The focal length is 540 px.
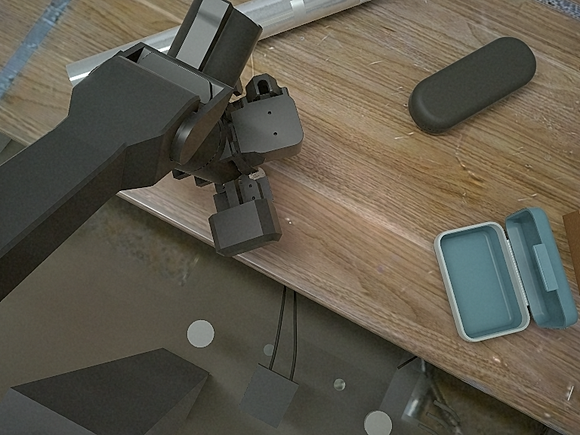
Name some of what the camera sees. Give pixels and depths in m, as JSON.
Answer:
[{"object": "light blue hinged box", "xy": [486, 274], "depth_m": 0.603}, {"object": "black glasses case", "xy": [501, 75], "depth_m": 0.616}]

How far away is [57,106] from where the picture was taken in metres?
0.620

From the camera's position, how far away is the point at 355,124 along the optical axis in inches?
24.90

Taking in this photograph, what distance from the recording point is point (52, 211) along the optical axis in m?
0.258

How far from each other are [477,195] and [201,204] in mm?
319

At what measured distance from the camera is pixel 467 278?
0.601 meters

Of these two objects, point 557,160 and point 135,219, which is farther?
point 135,219

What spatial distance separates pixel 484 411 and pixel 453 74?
110.0cm

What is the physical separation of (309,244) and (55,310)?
105.7 cm

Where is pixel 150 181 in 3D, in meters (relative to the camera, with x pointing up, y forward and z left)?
(0.023, 0.339, 0.088)

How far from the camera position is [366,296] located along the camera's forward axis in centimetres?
59.5

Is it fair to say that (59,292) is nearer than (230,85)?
No

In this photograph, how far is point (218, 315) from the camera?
56.42 inches

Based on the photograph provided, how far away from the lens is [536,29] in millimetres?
667

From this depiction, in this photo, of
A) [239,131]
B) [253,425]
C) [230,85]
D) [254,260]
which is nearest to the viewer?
[230,85]

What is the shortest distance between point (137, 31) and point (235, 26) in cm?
29.8

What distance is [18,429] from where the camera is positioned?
0.554 metres

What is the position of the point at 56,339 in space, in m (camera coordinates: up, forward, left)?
(-0.319, 1.402, 0.610)
